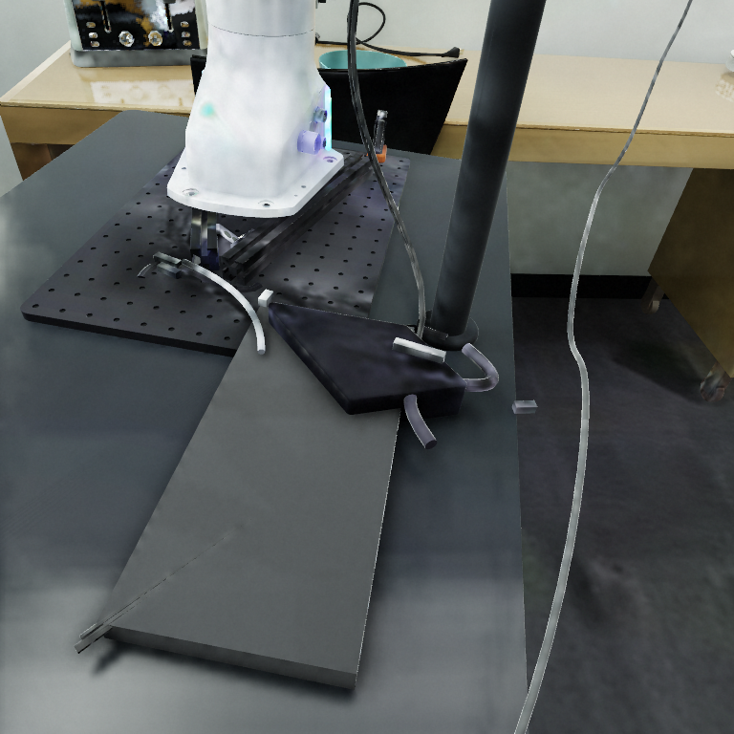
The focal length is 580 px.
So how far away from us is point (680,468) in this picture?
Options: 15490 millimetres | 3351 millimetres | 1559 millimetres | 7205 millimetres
1559 millimetres

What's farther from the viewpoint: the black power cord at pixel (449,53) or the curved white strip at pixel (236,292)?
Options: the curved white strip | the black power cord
the black power cord

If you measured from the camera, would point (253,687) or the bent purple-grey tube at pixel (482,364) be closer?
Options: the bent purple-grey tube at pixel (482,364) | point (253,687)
point (253,687)

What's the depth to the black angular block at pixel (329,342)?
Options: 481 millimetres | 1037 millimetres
481 millimetres

